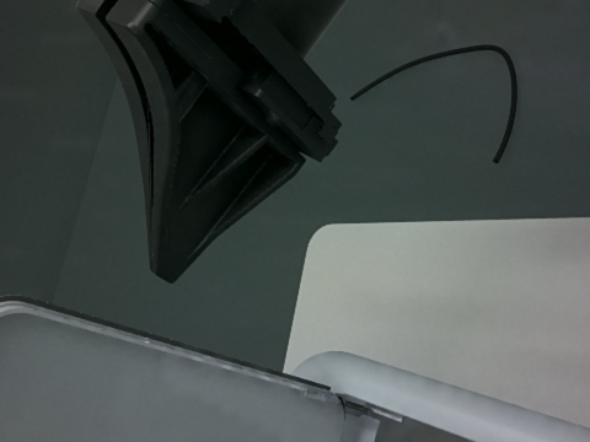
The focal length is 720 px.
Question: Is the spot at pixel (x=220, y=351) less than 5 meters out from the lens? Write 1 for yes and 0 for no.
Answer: 1

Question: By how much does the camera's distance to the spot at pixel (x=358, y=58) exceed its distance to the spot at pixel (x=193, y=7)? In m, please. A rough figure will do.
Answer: 1.7 meters

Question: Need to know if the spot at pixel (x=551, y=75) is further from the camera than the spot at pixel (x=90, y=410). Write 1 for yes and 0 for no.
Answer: 1

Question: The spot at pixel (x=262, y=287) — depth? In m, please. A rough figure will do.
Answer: 1.9 meters

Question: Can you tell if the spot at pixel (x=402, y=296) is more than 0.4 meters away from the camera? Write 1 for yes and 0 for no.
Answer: 1

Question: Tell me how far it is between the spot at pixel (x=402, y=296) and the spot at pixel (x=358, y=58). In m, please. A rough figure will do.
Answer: 1.3 meters

